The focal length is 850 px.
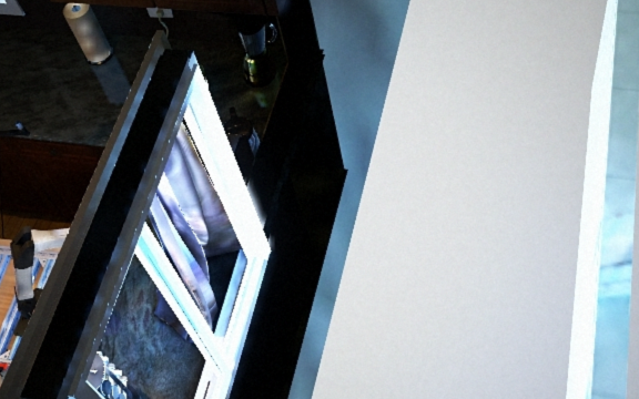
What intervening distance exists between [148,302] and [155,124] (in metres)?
1.23

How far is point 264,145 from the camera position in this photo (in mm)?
3152

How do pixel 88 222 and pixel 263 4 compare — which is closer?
pixel 88 222

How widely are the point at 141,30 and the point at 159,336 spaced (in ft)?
5.07

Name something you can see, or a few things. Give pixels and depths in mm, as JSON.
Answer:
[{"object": "paper towel roll", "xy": [99, 44], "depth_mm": 3807}]

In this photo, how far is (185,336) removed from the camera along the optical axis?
9.816 ft

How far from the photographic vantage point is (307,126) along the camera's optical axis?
4244mm

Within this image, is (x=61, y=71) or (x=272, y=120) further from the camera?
(x=61, y=71)

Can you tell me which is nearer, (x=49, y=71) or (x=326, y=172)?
(x=49, y=71)

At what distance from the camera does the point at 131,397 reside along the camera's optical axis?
290.1cm

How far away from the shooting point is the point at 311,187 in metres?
4.45

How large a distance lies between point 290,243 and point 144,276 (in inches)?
28.76

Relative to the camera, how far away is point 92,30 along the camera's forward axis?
3.74 meters

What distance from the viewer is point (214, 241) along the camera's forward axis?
311.5 centimetres

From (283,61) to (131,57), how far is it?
718 millimetres

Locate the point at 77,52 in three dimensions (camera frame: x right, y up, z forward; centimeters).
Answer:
(-112.6, 68.3, 394.6)

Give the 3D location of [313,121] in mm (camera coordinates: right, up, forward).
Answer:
(-30, 386, 4194)

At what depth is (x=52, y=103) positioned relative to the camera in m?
3.79
